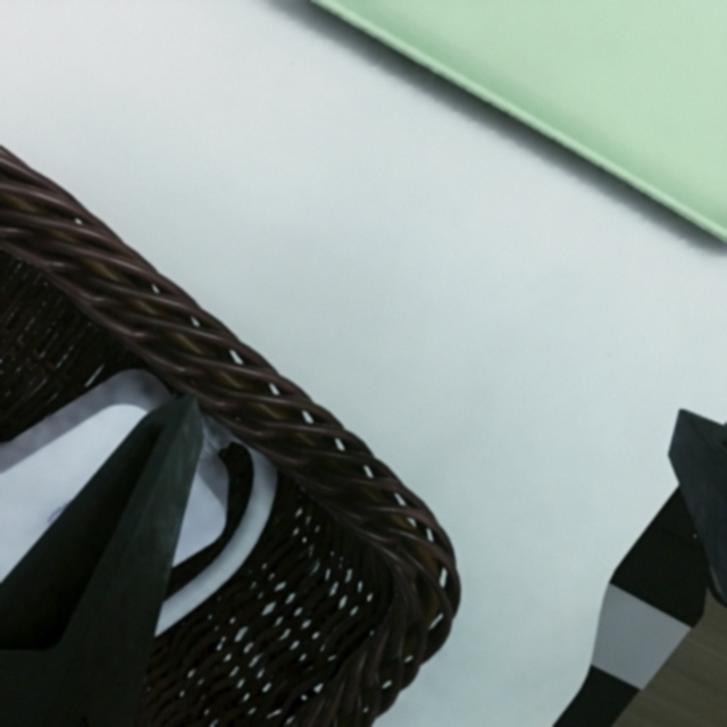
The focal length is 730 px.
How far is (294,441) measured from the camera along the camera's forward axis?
6.65 inches

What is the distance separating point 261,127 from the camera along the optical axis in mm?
245

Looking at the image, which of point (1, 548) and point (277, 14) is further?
point (277, 14)

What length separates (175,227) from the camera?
25.0cm

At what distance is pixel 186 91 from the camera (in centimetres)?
23.9

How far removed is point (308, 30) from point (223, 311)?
0.099m

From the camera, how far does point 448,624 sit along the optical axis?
19.1cm

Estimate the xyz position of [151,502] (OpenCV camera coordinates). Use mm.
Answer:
(-29, 19, 100)

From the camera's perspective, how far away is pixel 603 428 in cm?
29.7

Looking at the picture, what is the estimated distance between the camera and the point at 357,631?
0.677 ft

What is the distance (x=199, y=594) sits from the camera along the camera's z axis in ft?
0.699

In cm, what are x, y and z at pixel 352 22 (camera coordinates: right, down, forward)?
(-0.3, -10.5, 22.5)

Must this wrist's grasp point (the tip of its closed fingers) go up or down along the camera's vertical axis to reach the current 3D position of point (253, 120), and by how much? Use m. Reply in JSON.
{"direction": "up", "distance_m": 0.091}

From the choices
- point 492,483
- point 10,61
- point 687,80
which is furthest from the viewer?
point 492,483

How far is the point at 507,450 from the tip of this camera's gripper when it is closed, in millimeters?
176

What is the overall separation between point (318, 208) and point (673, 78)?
0.436 feet

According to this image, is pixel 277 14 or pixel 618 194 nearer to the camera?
pixel 277 14

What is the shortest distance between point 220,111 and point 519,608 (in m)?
0.234

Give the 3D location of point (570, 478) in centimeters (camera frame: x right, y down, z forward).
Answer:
(8.6, 4.8, 30.2)

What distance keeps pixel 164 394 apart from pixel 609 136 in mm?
178

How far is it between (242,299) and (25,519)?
4.11 inches

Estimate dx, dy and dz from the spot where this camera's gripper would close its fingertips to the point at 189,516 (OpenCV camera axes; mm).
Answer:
(-60, 32, 74)

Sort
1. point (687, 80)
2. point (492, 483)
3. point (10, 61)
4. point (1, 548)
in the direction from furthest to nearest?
point (492, 483) → point (687, 80) → point (10, 61) → point (1, 548)

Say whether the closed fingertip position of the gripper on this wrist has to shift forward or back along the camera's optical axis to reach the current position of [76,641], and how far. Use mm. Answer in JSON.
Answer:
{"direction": "back", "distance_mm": 49}

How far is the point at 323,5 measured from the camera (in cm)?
22.2

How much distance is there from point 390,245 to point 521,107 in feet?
0.213

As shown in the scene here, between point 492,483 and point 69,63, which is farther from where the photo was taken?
point 492,483
